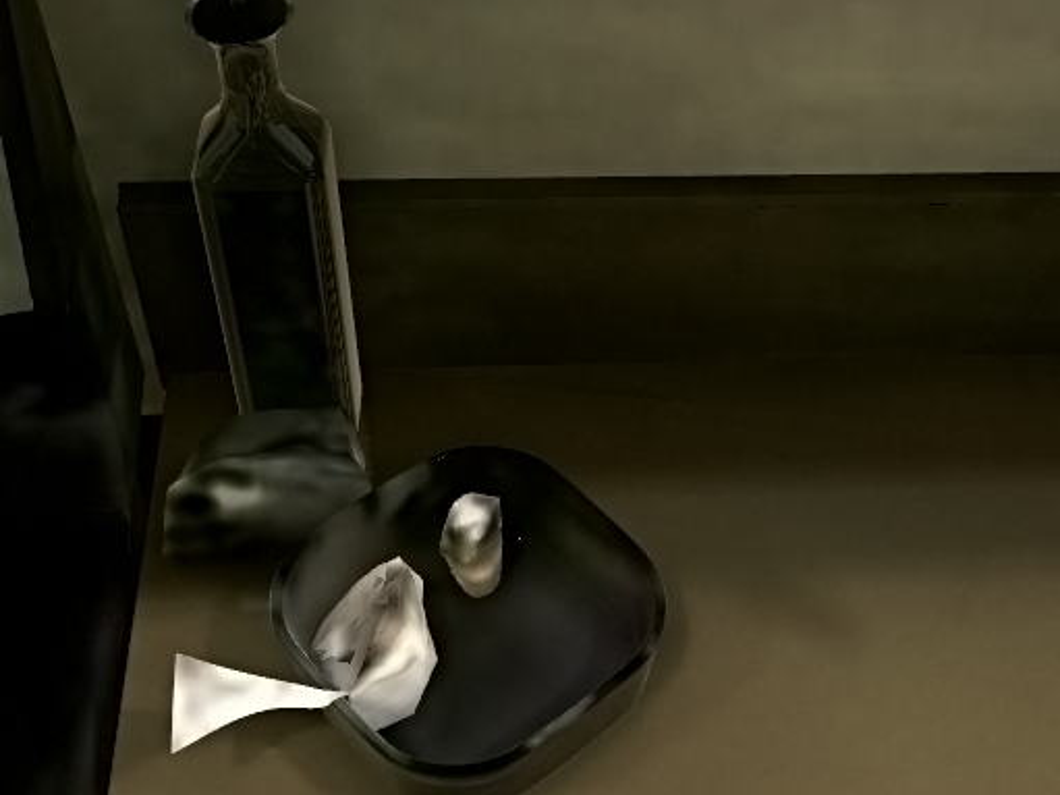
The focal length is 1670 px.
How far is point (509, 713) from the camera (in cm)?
66.8
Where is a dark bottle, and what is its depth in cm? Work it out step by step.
Location: (268, 171)
Edges: (191, 174), (333, 157)
Size in the image = √((333 − 191)² + (174 − 157)²) = 143 px
Physical size ≈ 5.5 cm
Distance = focal length × physical size ÷ size in the image = 1670 × 5.5 ÷ 143 = 64.2 cm
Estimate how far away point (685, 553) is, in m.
0.73
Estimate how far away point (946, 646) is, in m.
0.71
